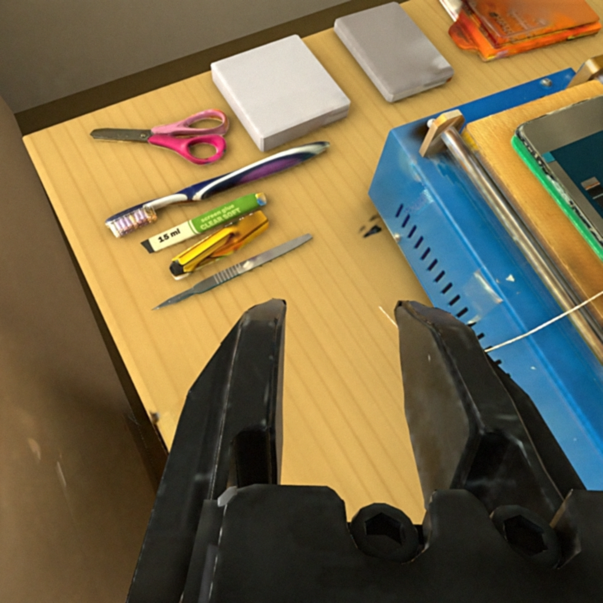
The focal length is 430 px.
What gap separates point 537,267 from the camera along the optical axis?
240 millimetres

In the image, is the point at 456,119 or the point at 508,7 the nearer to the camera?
the point at 456,119

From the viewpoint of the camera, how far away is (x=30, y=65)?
1.209 meters

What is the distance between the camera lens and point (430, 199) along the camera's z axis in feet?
0.938

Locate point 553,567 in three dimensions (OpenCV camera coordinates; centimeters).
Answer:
(1.8, 1.9, 3.1)

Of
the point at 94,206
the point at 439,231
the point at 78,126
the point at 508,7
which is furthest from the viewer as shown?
the point at 508,7

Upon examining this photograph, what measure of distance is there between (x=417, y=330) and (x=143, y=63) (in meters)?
1.592

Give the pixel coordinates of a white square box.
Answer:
(285, 111)

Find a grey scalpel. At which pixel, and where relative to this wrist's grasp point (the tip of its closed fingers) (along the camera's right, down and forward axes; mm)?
(253,261), offset (-48, -32, 230)

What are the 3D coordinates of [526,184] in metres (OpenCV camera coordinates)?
(0.133, -0.069, 0.256)

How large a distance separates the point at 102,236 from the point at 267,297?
14.1 cm

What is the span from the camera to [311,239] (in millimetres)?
357

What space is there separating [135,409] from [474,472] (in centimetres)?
106.1

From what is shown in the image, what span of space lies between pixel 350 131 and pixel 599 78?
0.626 feet

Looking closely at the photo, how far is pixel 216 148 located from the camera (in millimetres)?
378

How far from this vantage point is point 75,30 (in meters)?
1.194

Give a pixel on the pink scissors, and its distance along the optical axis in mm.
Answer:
(174, 143), 373 mm

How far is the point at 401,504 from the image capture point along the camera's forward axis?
0.945 ft

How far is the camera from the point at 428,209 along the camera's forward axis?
0.956 feet
